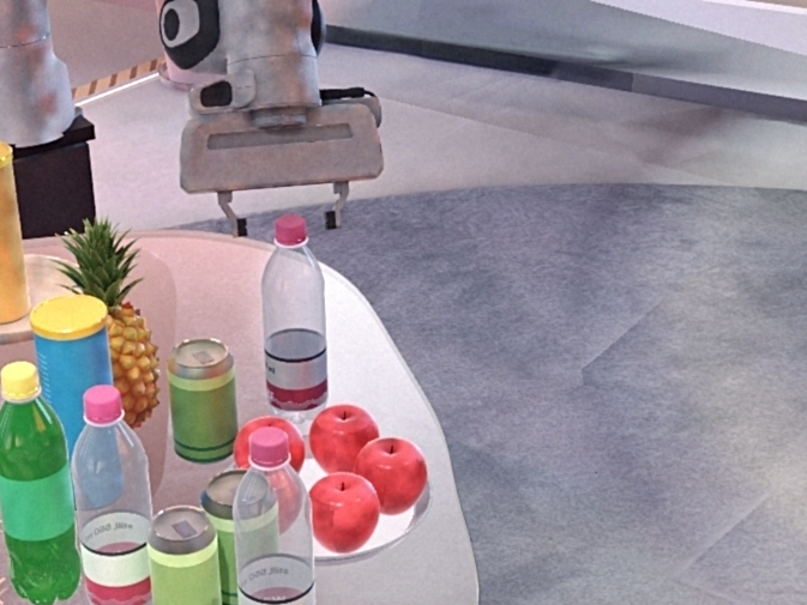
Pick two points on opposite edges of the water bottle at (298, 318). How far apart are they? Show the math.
Physical size: about 6.3 cm
Edge pixels: (262, 320), (325, 318)
Size in the image = sqrt((325 - 262)^2 + (320 - 318)^2) = 63 px
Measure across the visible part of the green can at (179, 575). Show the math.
Physical size: about 5.7 cm
Edge pixels: (151, 578), (219, 573)
Size in the image = sqrt((219 - 151)^2 + (578 - 573)^2) = 68 px
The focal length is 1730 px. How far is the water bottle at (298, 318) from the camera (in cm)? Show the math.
Distance from the camera = focal length * physical size / size in the image = 1730 * 6.3 / 63 = 173.0 cm
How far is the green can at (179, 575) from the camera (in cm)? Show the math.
Distance from the camera = focal length * physical size / size in the image = 1730 * 5.7 / 68 = 145.0 cm
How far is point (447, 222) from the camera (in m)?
3.081
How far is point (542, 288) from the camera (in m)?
2.853
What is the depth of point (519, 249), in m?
2.978
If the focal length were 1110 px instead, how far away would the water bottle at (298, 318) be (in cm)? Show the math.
Distance from the camera = focal length * physical size / size in the image = 1110 * 6.3 / 63 = 111.0 cm
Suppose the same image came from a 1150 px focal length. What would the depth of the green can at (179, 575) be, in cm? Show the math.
Distance from the camera = focal length * physical size / size in the image = 1150 * 5.7 / 68 = 96.4 cm
